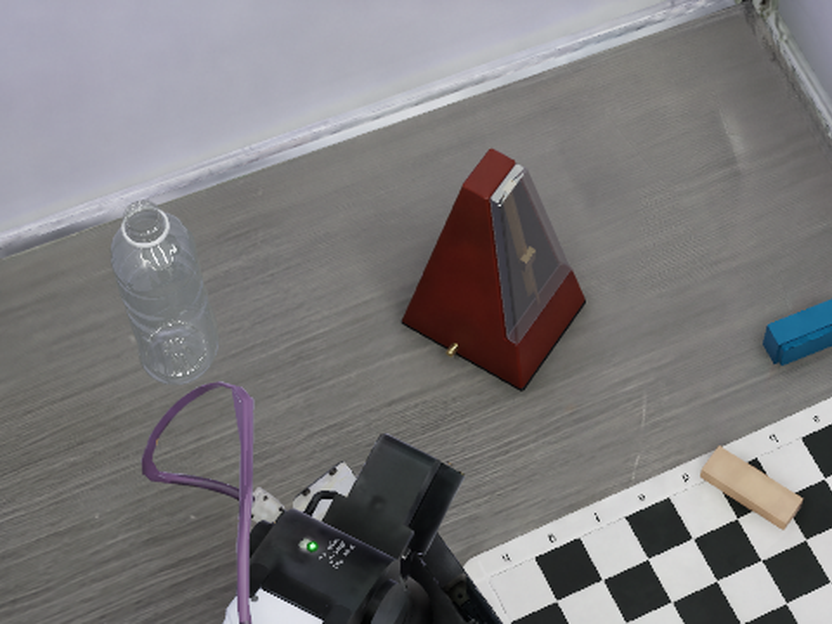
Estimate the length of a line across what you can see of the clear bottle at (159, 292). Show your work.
Physical size ≈ 5.8 cm
Endpoints: (123, 302), (204, 280)
Size in the image = √((204 - 123)² + (302 - 280)²) = 84 px
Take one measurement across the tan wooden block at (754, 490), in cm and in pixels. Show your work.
Physical size ≈ 7.6 cm
Endpoints: (707, 460), (795, 516)
Size in the image = √((795 - 707)² + (516 - 460)²) = 104 px
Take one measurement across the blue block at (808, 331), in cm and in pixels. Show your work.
Physical size ≈ 3.4 cm
Endpoints: (800, 312), (816, 351)
Size in the image = √((816 - 800)² + (351 - 312)²) = 42 px
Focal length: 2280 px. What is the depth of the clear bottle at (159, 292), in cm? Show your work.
Depth = focal length · physical size / size in the image = 2280 · 5.8 / 84 = 157.4 cm
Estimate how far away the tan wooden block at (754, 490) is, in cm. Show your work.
Depth = focal length · physical size / size in the image = 2280 · 7.6 / 104 = 166.6 cm
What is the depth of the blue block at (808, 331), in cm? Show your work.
Depth = focal length · physical size / size in the image = 2280 · 3.4 / 42 = 184.6 cm
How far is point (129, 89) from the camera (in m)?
1.718
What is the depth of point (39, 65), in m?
1.648
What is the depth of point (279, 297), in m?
1.753
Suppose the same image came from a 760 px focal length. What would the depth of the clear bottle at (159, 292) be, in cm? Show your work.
Depth = focal length · physical size / size in the image = 760 · 5.8 / 84 = 52.5 cm
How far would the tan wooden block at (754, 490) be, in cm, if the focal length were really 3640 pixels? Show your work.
Depth = focal length · physical size / size in the image = 3640 · 7.6 / 104 = 266.0 cm
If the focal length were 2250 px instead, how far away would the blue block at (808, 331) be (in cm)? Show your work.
Depth = focal length · physical size / size in the image = 2250 · 3.4 / 42 = 182.1 cm
